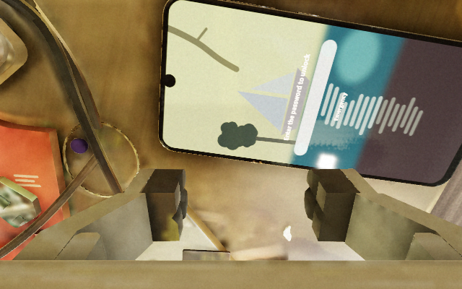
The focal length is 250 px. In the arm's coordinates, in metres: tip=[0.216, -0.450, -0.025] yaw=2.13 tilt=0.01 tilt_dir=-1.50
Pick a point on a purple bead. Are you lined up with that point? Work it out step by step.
Purple bead: at (74, 145)
Going straight down, the gripper lands at: (241, 140)
Gap right in the image ≈ -0.092 m
Gap up in the image ≈ -0.006 m
Image right, in the arm's axes = (cos(yaw), sin(yaw)) = (cos(2.13), sin(2.13)) = (-0.531, 0.848)
Image up, in the arm's axes = (-sin(yaw), cos(yaw)) = (-0.848, -0.531)
Move = gap right · image right + gap up · image up = -0.092 · (-0.531, 0.848) + (-0.006) · (-0.848, -0.531) = (0.054, -0.075) m
Target = tip + move = (0.216, -0.450) + (0.054, -0.075) = (0.270, -0.525) m
Length of the move = √(0.054² + (-0.075)²) = 0.092 m
Lined up (within 0.02 m)? 0.092 ≥ 0.02, so no
